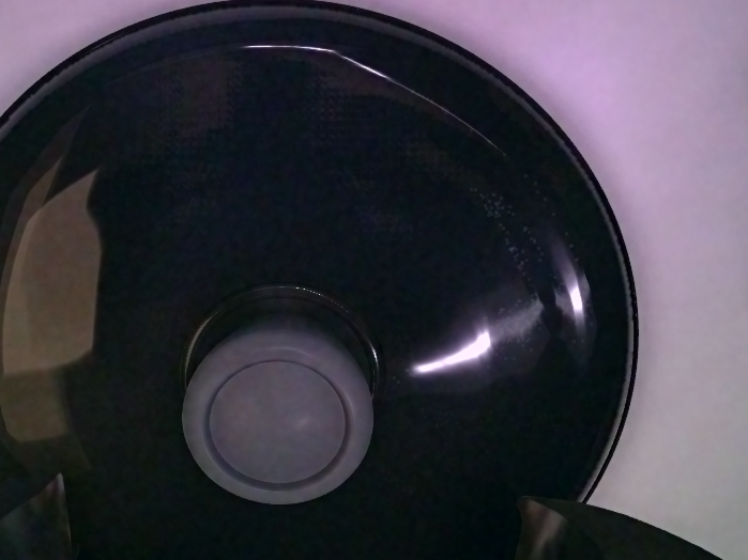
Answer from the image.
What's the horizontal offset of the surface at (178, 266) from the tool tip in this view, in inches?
0.7 in to the left.
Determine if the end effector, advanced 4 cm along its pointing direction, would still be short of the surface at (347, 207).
no
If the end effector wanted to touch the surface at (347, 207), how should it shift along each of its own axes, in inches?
It's 0.3 in to the right, 1.4 in up and 0.9 in forward.
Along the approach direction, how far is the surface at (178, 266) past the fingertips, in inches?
0.8 in or so.
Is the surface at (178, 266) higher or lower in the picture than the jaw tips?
In the picture, the surface at (178, 266) appears higher than the jaw tips.
